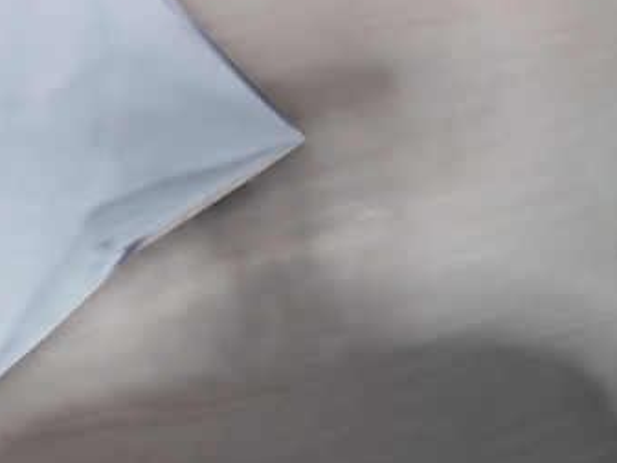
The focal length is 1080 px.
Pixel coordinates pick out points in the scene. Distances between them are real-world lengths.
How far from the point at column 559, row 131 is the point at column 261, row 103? 16.7 centimetres
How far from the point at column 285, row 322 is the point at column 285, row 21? 16.1 centimetres
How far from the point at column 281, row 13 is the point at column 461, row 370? 20.9 centimetres
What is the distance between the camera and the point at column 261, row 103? 52.9 centimetres
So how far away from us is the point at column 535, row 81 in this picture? 58.8 centimetres
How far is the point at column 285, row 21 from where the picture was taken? 57.5 centimetres
